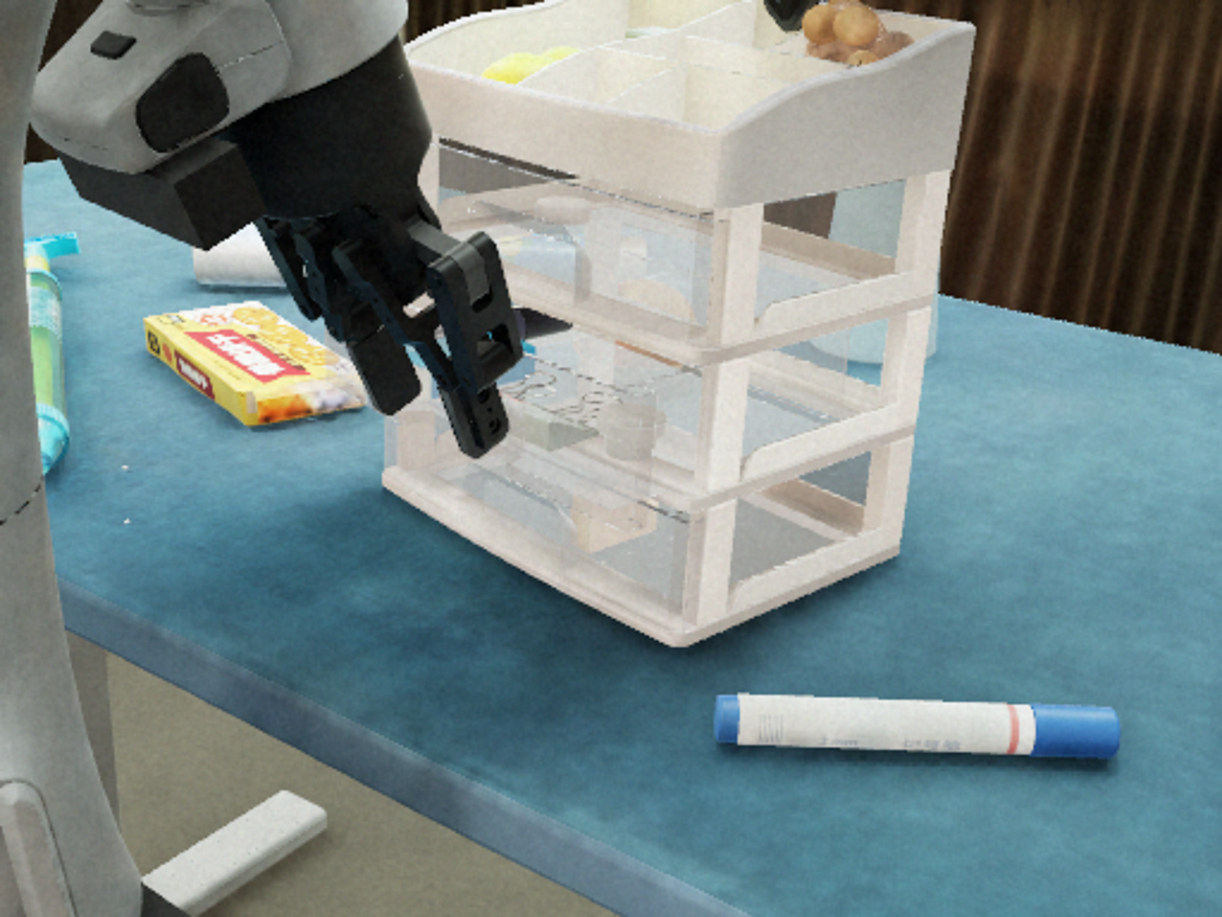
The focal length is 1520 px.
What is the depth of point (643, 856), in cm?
49.9
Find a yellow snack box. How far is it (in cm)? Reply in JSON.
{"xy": [247, 342], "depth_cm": 88.8}
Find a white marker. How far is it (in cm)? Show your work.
Pixel: (748, 729)
Edges: (714, 718), (1035, 730)
Size in the image = √((1035 − 714)² + (730 − 718)²) = 321 px
True size ≈ 11.7 cm
Distance = focal length × true size ÷ size in the image = 1520 × 11.7 ÷ 321 = 55.4 cm
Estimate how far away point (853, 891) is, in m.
0.486
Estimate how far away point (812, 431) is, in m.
0.637
